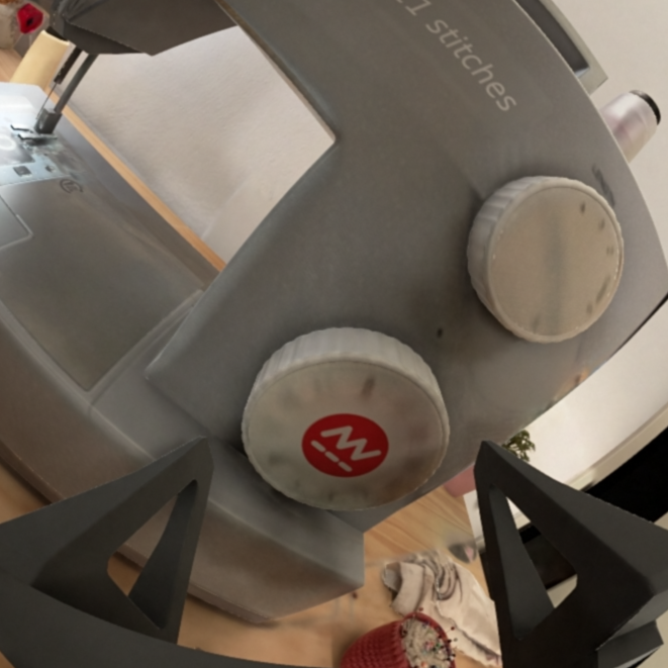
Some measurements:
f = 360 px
You point straight at the grey sewing machine at pixel (91, 314) after moving 10.4 cm to the left and 3.9 cm up.
To line the gripper up with the point at (11, 197), it should move 15.8 cm to the left and 9.6 cm up.
To line the gripper up with the point at (44, 212) in its own frame, it must move 8.5 cm up.
